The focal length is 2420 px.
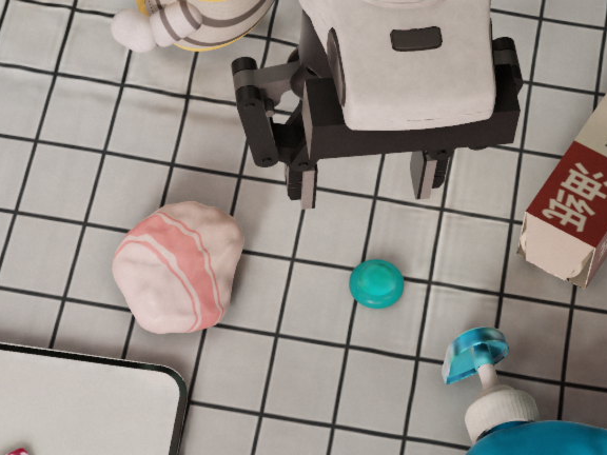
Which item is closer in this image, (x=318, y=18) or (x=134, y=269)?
(x=318, y=18)

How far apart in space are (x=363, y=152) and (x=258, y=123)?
0.10m

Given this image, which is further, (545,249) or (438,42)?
(545,249)

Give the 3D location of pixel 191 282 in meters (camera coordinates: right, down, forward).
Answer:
(-0.059, 0.029, 1.261)

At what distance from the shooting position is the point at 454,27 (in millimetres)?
1020

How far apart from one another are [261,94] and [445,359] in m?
0.20

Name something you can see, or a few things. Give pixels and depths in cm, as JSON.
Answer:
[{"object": "small teal disc", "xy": [387, 287], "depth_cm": 128.0}, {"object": "long baking paper box", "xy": [593, 191], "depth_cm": 127.7}]

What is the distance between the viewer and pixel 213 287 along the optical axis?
1.26 meters

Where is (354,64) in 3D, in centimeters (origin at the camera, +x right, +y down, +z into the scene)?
(2.1, -6.8, 101.2)

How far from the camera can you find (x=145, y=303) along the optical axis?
1.26 metres

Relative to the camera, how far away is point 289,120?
46.32 inches

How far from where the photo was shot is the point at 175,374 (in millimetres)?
1249

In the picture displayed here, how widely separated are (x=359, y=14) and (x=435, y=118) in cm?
5.4

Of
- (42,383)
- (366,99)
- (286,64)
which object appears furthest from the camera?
(42,383)

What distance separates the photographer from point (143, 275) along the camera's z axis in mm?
1263

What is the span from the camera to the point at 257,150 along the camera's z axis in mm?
1154

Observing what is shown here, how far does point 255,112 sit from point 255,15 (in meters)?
0.21

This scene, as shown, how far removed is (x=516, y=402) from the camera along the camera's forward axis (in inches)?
47.34
